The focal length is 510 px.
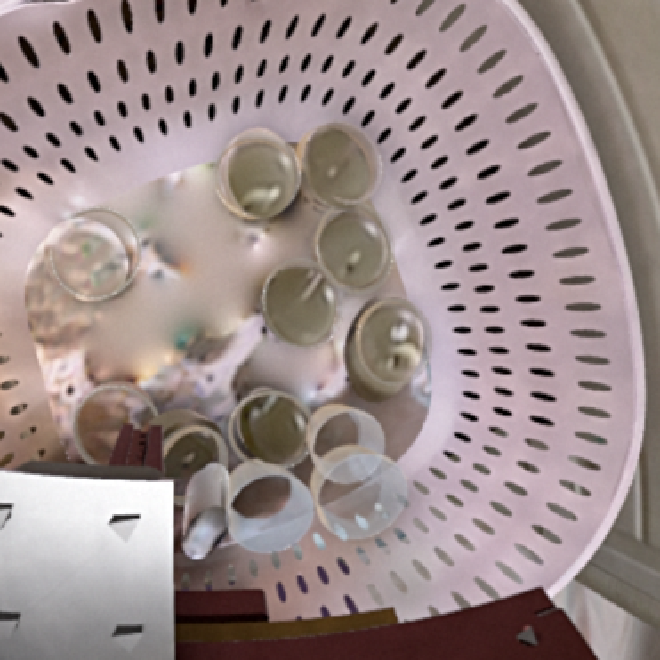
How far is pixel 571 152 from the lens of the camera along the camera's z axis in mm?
194

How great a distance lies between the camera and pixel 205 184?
24.4cm

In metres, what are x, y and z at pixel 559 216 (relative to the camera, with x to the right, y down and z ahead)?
(0.107, -0.046, 0.213)

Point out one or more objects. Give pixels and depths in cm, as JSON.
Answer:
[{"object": "pink plastic basket", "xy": [184, 321], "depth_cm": 24.5}, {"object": "small round container", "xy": [292, 310], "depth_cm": 24.9}, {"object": "translucent cup", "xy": [294, 516], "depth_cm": 25.8}]

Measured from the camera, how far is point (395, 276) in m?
0.284

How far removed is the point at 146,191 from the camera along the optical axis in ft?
0.766

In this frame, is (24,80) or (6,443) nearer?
(24,80)

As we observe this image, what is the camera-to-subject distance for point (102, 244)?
0.214 m

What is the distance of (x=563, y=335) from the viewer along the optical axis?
236 millimetres

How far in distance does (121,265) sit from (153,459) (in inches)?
4.73

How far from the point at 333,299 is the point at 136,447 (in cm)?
14.0

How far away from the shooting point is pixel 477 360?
28.5 centimetres

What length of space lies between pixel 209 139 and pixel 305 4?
0.287ft

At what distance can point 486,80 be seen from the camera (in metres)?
0.204

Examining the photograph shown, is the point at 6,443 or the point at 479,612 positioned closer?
the point at 479,612

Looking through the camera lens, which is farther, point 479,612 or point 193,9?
point 193,9

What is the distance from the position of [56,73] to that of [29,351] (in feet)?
0.449

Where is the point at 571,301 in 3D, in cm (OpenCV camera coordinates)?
(11.7, -0.9, 22.6)
